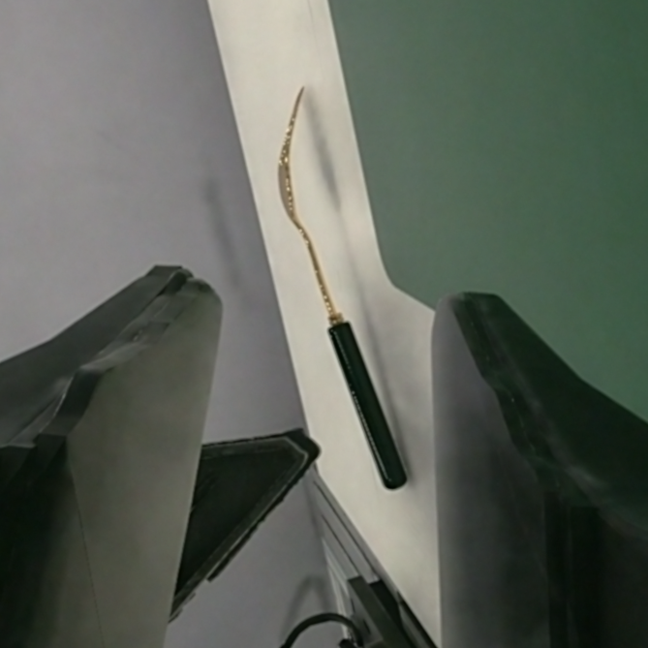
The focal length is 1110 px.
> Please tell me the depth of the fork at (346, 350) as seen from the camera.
51.8 centimeters, roughly.
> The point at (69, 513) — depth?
Looks like 8.5 centimeters.
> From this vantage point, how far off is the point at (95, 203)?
I'd say 81.8 centimeters.
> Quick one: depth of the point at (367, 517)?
Approximately 67.1 centimeters.
